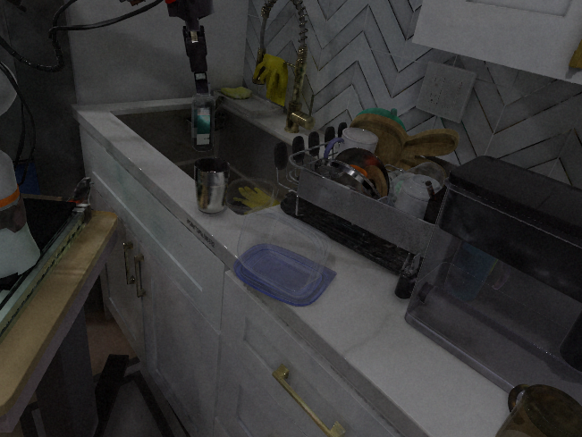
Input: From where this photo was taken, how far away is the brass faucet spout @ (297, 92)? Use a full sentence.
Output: The camera is separated from the brass faucet spout @ (297, 92) by 1.24 m.
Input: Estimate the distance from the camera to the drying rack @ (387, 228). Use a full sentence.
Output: The range from the camera to the drying rack @ (387, 228) is 0.69 m.
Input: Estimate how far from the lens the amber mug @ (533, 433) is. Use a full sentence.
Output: Looking through the camera, the amber mug @ (533, 433) is about 0.41 m away.
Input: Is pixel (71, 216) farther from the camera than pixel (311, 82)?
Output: No
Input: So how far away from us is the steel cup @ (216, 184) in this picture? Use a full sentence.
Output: The steel cup @ (216, 184) appears at a camera distance of 0.76 m.
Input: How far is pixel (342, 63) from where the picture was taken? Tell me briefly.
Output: Judging by eye, pixel (342, 63) is 1.20 m from the camera.
